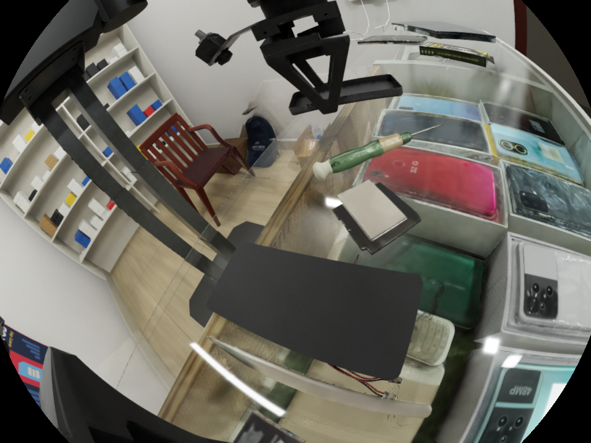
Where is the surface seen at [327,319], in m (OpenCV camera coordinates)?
(0.015, 0.046, 0.094)

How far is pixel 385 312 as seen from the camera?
8.6 cm

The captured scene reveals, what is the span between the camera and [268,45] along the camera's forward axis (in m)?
0.12

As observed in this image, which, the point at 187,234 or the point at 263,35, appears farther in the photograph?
the point at 187,234

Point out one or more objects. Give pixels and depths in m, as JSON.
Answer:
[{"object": "black tablet", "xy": [396, 39], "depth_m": 0.395}, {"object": "small grey plate", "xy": [377, 217], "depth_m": 0.131}, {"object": "green screwdriver", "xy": [344, 161], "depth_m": 0.159}]

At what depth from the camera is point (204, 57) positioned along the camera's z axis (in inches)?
6.17

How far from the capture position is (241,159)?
1.64m

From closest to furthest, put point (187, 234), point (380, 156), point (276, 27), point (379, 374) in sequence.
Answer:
point (379, 374) → point (276, 27) → point (380, 156) → point (187, 234)

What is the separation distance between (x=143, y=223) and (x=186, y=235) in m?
1.39

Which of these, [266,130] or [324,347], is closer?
[324,347]

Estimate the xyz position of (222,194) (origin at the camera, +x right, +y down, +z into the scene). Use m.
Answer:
(-0.660, -0.242, 1.887)

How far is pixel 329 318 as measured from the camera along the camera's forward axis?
0.09 meters

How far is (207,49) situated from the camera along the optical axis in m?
0.15

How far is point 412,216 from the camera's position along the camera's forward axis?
122 millimetres

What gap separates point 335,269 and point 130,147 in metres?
0.55

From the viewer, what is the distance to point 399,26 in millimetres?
509

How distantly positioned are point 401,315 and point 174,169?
1499 millimetres

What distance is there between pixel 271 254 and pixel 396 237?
75 mm
